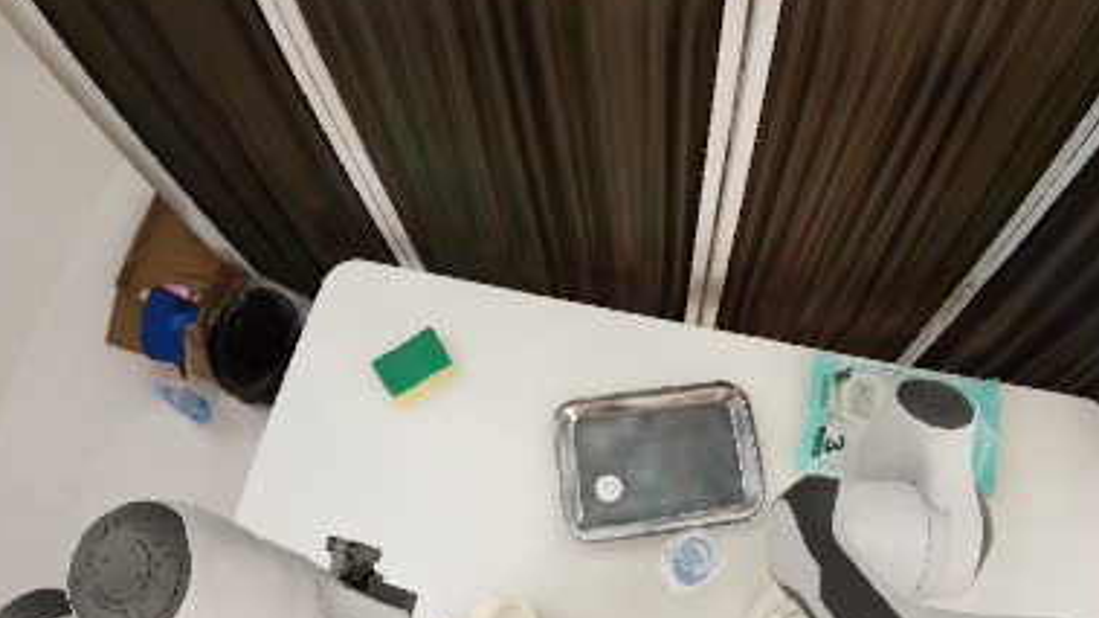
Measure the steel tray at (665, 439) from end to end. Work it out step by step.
Actual size: about 25.5 cm
Opposite edges: (557, 475), (759, 446)
Apparent size = sqrt((759 - 557)^2 + (475 - 446)^2) = 204 px
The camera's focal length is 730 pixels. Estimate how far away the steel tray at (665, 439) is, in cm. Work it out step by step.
Distance = focal length * actual size / apparent size = 730 * 25.5 / 204 = 91.2 cm
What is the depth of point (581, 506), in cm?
87.8
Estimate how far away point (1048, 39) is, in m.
0.663
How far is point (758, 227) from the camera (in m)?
0.986
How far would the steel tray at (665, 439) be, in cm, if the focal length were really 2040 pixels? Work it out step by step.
Distance = focal length * actual size / apparent size = 2040 * 25.5 / 204 = 255.0 cm
